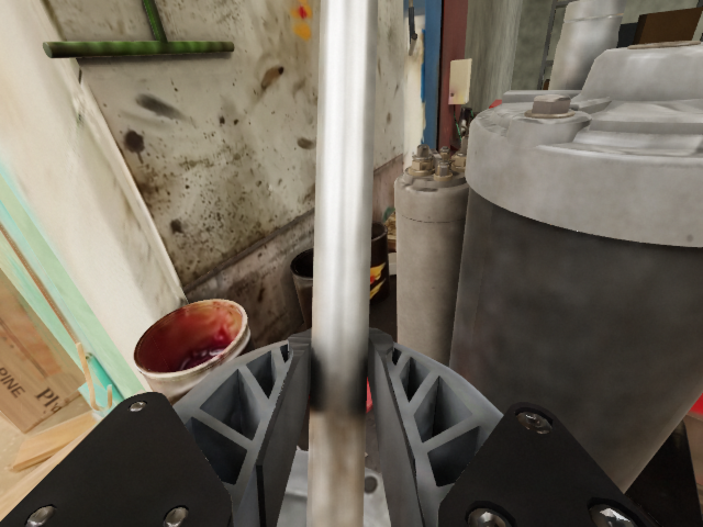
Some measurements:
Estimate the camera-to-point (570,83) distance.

approximately 6.4 in

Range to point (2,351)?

approximately 52.8 in

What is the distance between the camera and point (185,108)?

approximately 13.5 in

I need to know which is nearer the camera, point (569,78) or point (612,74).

point (612,74)

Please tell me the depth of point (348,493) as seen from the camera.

approximately 3.6 in

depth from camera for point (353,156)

approximately 3.6 in

